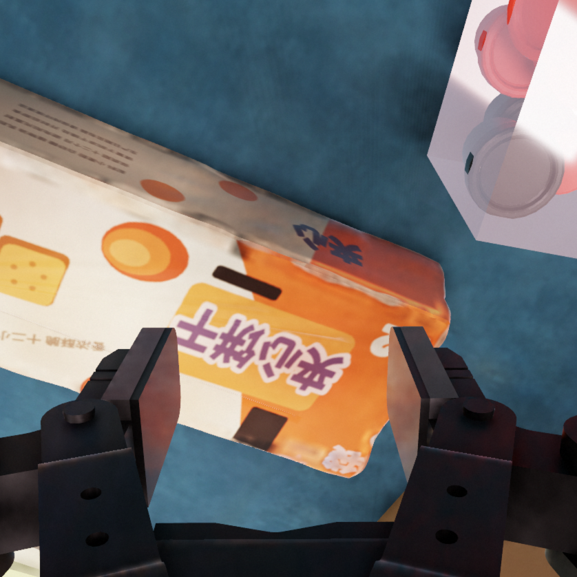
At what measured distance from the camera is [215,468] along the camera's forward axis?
1.172 ft

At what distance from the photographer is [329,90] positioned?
0.888 feet

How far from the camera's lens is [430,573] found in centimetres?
6.8

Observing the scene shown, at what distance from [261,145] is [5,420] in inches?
7.33

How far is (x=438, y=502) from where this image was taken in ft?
0.270

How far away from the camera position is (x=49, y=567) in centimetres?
7.3

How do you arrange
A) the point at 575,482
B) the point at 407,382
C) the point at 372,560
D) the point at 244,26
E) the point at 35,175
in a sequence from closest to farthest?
1. the point at 372,560
2. the point at 575,482
3. the point at 407,382
4. the point at 35,175
5. the point at 244,26

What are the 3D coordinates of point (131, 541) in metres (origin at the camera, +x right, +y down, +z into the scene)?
(-0.017, 0.028, 0.076)

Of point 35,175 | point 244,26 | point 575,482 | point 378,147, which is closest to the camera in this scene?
point 575,482

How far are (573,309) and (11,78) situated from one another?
25.3cm

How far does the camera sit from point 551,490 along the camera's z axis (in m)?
0.106

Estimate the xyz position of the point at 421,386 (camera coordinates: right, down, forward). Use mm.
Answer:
(24, 17, 124)

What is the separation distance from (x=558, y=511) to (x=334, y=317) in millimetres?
152

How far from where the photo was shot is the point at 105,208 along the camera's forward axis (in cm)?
23.5

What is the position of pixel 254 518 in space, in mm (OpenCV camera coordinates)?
(-18, 123, 374)

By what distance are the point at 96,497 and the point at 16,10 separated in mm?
225

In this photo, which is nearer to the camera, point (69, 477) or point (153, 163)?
point (69, 477)

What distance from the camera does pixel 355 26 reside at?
260 millimetres

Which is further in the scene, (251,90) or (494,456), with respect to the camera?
(251,90)

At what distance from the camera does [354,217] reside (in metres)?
0.294

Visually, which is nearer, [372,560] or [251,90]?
[372,560]

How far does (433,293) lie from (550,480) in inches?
6.67
